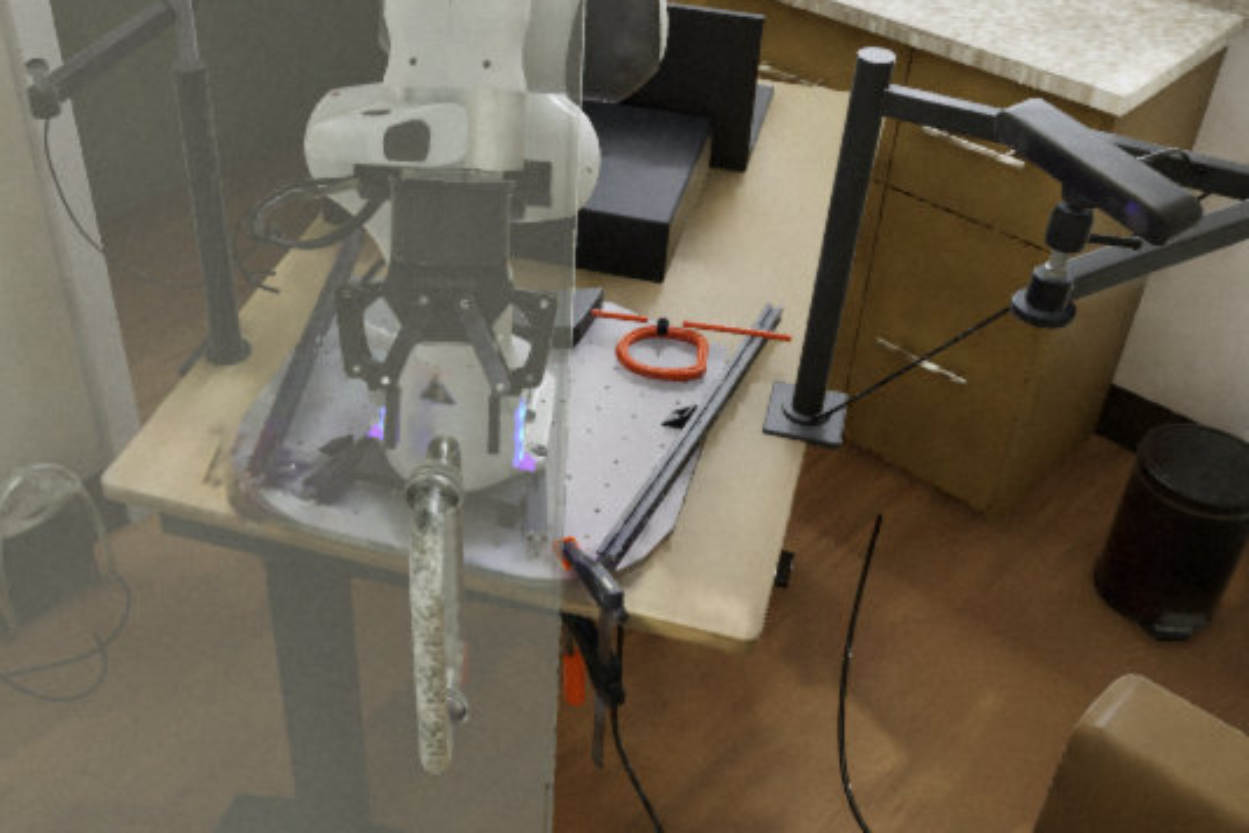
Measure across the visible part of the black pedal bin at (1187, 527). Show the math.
Physical span ~ 35.2 cm
Opposite edges: (1143, 629), (1217, 428)
Apparent span = sqrt((1217 - 1143)**2 + (629 - 428)**2) = 214 px
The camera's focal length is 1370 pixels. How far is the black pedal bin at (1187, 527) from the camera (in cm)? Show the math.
Distance from the camera = focal length * physical span / apparent span = 1370 * 35.2 / 214 = 225.3 cm
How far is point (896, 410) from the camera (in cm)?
252.6
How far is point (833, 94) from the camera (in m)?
2.15
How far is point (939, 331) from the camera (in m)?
2.38
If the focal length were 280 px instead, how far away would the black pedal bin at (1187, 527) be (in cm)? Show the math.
Distance from the camera = focal length * physical span / apparent span = 280 * 35.2 / 214 = 46.1 cm
